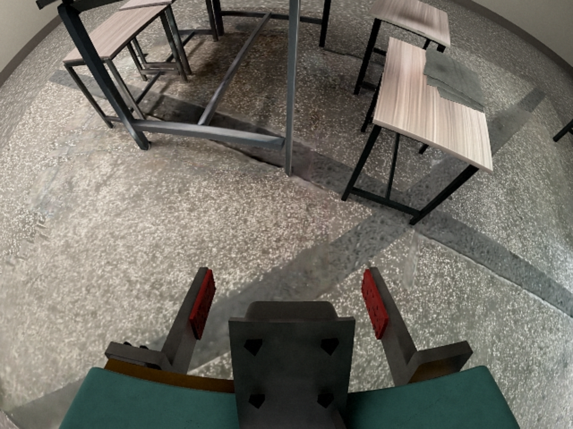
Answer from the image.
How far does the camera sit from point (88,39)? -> around 49 centimetres
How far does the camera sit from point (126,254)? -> around 81 centimetres
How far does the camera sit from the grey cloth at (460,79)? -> around 58 centimetres
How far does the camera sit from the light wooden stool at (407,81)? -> around 56 centimetres
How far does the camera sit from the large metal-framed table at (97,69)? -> around 57 centimetres
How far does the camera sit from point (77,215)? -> around 86 centimetres
